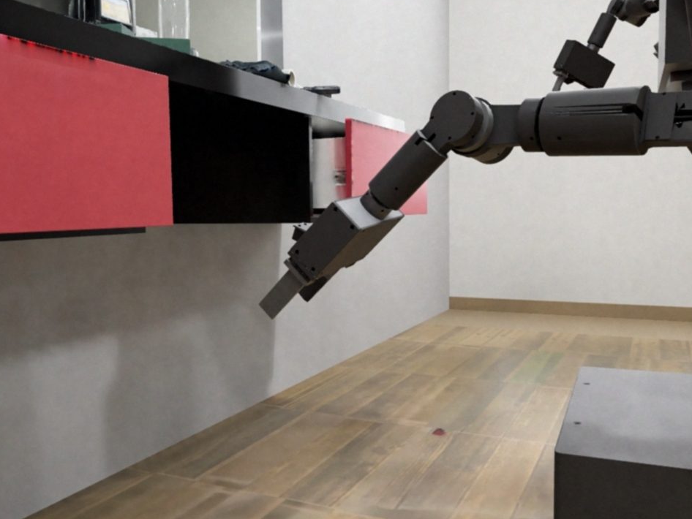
Q: which is nearer, point [298, 498] or point [185, 286]
A: point [298, 498]
Q: Is the clear bottle at [175, 5] or point [510, 458] the nearer one?
A: the clear bottle at [175, 5]
Q: Please tell me the depth of point [145, 498] as seen from the camera. A rough figure will do.
A: 5 ft
Q: If I drew a straight line from the clear bottle at [175, 5] to point [509, 393], how long would it be? A rough figure will do.
A: 5 ft
